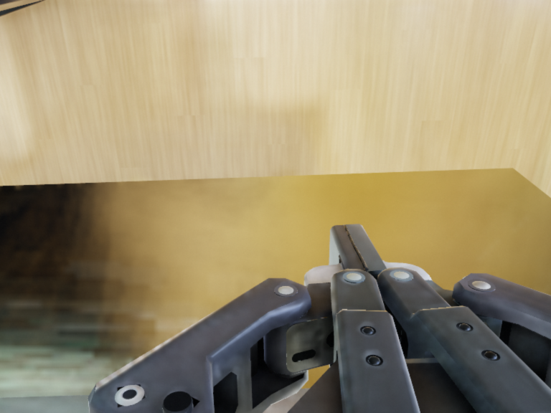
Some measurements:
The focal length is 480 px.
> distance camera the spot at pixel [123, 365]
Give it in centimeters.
17.2cm
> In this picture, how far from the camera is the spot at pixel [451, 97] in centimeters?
99.3cm
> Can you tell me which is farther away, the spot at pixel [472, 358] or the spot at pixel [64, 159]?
the spot at pixel [64, 159]
